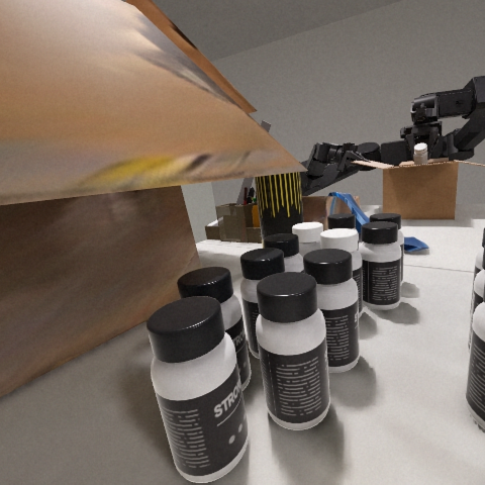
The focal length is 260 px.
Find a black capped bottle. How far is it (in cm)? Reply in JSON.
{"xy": [285, 389], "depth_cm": 17.0}
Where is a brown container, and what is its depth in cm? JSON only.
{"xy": [239, 228], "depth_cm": 69.2}
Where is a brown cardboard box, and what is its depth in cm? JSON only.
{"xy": [432, 189], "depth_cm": 71.4}
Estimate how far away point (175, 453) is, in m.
0.152
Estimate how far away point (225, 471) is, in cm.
15.5
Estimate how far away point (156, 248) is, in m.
0.347
